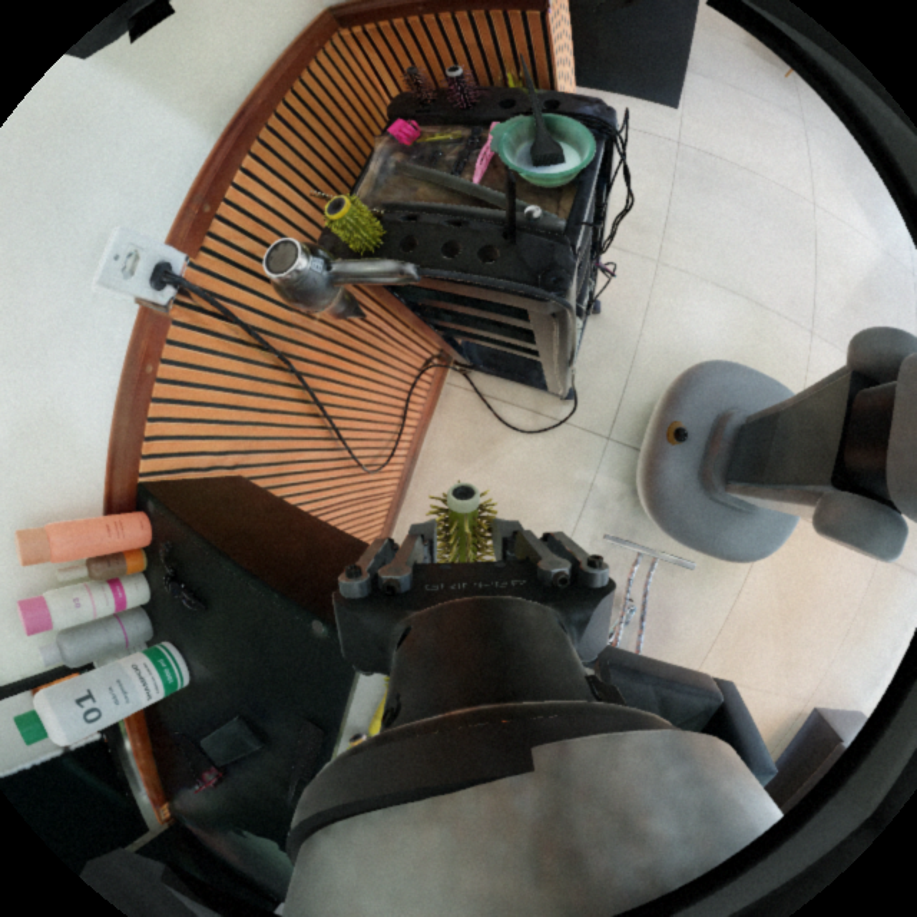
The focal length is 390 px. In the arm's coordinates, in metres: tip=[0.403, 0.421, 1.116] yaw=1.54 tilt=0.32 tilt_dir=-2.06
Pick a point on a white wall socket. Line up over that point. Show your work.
White wall socket: at (119, 281)
Going straight down, the gripper lands at: (543, 466)
Gap right in the picture ≈ -0.374 m
Gap up in the picture ≈ 0.244 m
Picture right, in the arm's axes = (cos(yaw), sin(yaw)) = (cos(1.54), sin(1.54)) = (0.031, 1.000)
Picture up, in the arm's axes = (-sin(yaw), cos(yaw)) = (-1.000, 0.031)
Move = gap right * picture right + gap up * picture up = -0.374 * (0.031, 1.000) + 0.244 * (-1.000, 0.031) = (-0.256, -0.366) m
Goal = tip + move = (0.403, 0.421) + (-0.256, -0.366) = (0.147, 0.055) m
Length of the move = sqrt((-0.256)^2 + (-0.366)^2) = 0.447 m
Lined up before moving (within 0.02 m)? 0.447 >= 0.02, so no
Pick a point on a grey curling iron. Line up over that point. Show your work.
Grey curling iron: at (493, 217)
Going straight down, the gripper lands at: (543, 466)
Gap right in the picture ≈ -0.002 m
Gap up in the picture ≈ 0.341 m
Picture right, in the arm's axes = (cos(yaw), sin(yaw)) = (cos(1.54), sin(1.54)) = (0.031, 1.000)
Picture up, in the arm's axes = (-sin(yaw), cos(yaw)) = (-1.000, 0.031)
Move = gap right * picture right + gap up * picture up = -0.002 * (0.031, 1.000) + 0.341 * (-1.000, 0.031) = (-0.341, 0.009) m
Goal = tip + move = (0.403, 0.421) + (-0.341, 0.009) = (0.062, 0.430) m
Length of the move = sqrt((-0.341)^2 + 0.009^2) = 0.341 m
Lined up before moving (within 0.02 m)? 0.341 >= 0.02, so no
